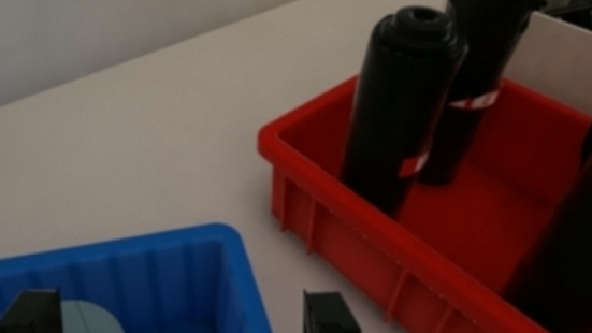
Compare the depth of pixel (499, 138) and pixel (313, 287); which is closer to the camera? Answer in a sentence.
Pixel (313, 287) is nearer the lens.
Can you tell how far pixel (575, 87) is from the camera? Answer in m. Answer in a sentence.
Pixel (575, 87) sits about 0.352 metres away.
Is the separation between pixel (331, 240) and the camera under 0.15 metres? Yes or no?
No.
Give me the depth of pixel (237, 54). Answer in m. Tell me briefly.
About 0.484 metres.
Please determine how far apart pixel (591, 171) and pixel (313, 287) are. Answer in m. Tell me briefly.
Around 0.159 metres.
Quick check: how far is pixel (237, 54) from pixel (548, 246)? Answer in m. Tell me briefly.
Estimated: 0.340 metres.
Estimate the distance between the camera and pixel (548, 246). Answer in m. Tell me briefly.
Close to 0.221 metres.
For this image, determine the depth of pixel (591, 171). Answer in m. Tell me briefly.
Looks like 0.198 metres.
